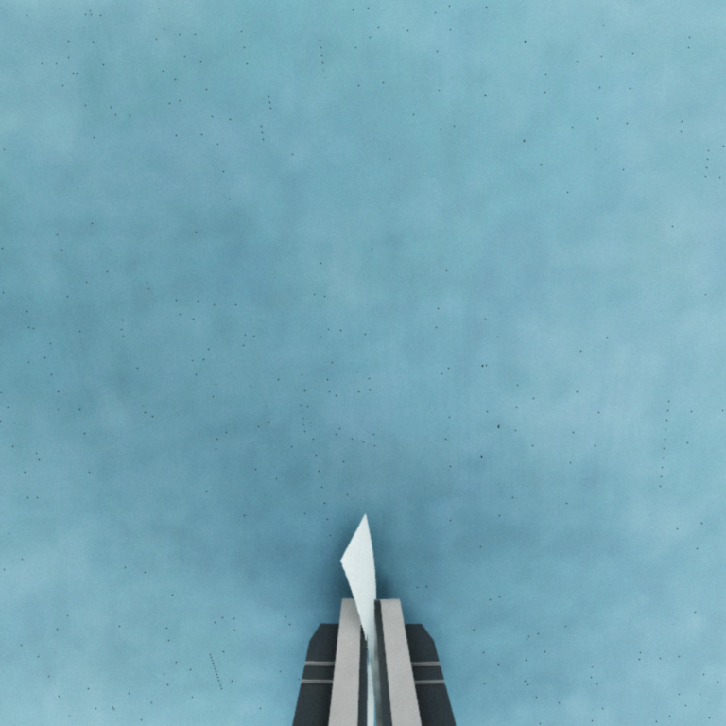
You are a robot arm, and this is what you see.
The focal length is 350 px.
The curved strip near (358, 579) has a depth from the camera of 3.2 inches.
distance from the spot at pixel (106, 679) to the curved strip near (358, 579) is roughly 3.4 inches
The depth of the spot at pixel (106, 679) is 3.9 inches.
Along the camera's viewing axis, the spot at pixel (621, 482) is 3.8 inches out.
The estimated distance from the spot at pixel (473, 451) to the spot at pixel (621, 482) is 1.7 inches.
